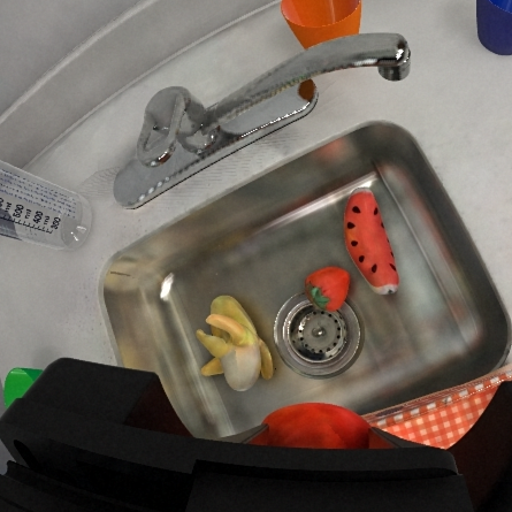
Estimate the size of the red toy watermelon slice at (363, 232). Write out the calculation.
True span ≈ 12.9 cm
Endpoints: (351, 192), (383, 294)
Span in the image = sqrt((383 - 351)^2 + (294 - 192)^2) = 107 px
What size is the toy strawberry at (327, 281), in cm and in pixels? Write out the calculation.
True span ≈ 5.3 cm
Endpoints: (327, 266), (327, 310)
Span in the image = 310 - 266 = 44 px
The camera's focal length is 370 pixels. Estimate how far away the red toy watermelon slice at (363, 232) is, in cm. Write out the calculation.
Distance = focal length * true span / span in the image = 370 * 12.9 / 107 = 44.6 cm
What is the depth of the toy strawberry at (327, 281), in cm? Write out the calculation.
Distance = focal length * true span / span in the image = 370 * 5.3 / 44 = 44.6 cm
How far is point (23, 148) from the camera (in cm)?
41.3
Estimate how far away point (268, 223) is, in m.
0.497
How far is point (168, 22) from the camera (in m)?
0.364
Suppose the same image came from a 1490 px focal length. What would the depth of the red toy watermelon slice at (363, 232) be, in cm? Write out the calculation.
Distance = focal length * true span / span in the image = 1490 * 12.9 / 107 = 179.6 cm
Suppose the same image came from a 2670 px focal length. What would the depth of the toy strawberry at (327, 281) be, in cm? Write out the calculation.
Distance = focal length * true span / span in the image = 2670 * 5.3 / 44 = 321.6 cm
